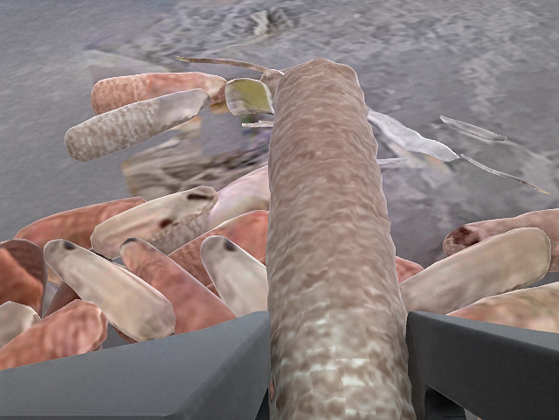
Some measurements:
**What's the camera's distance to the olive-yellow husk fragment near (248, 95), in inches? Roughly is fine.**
Its depth is about 14 inches.

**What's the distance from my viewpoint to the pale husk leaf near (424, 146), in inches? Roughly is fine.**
It's about 13 inches away.

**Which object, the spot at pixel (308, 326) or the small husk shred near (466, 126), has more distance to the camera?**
The small husk shred near (466, 126) is farther.

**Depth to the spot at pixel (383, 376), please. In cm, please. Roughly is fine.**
I'd estimate 9 centimetres.

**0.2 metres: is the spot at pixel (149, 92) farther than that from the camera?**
Yes.

